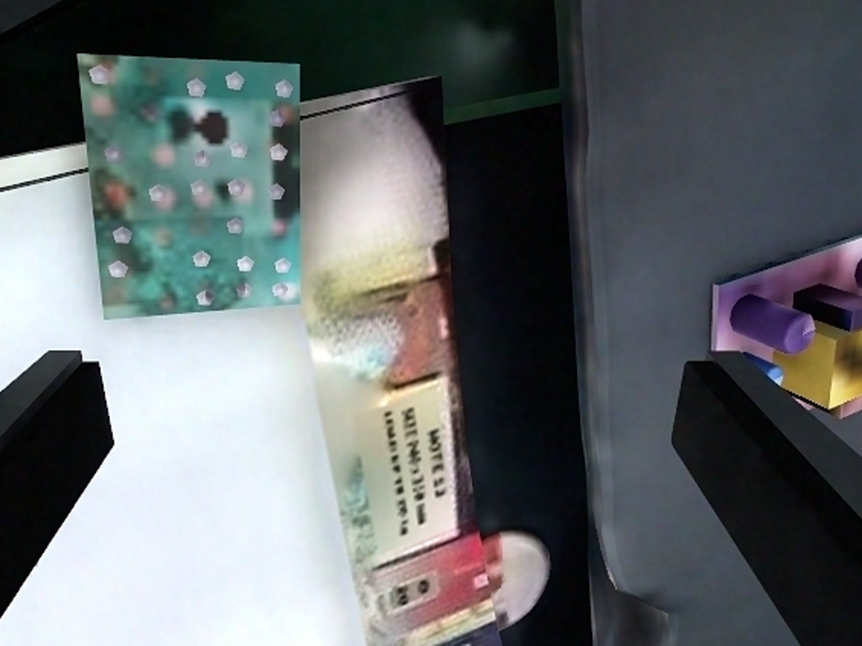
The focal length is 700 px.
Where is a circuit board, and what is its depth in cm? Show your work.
Pixel: (177, 162)
Edges: (188, 59), (188, 312)
Apparent size = 312 − 59 = 253 px
Real size ≈ 5.2 cm
Distance = focal length × real size / apparent size = 700 × 5.2 / 253 = 14.4 cm
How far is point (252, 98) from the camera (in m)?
0.14
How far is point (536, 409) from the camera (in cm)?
23.3
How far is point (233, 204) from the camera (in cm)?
14.9
